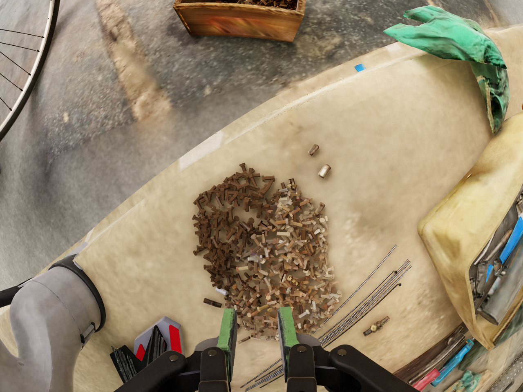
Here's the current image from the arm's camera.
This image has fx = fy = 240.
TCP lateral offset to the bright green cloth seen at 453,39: 23.7 cm right.
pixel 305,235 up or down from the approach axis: Up.
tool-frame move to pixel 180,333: 9.4 cm left; 10.0 cm down; 9.6 cm forward.
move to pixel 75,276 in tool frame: 24.0 cm left; 3.5 cm down; 9.3 cm forward.
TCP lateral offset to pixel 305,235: 4.8 cm right.
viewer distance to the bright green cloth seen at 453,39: 17.4 cm.
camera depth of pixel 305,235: 22.6 cm.
